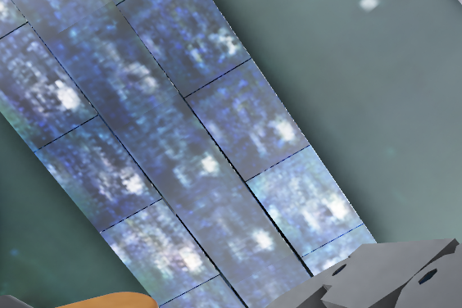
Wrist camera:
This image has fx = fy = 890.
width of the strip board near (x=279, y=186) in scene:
0.027 m
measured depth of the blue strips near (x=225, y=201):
0.325 m
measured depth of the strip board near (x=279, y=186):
0.324 m
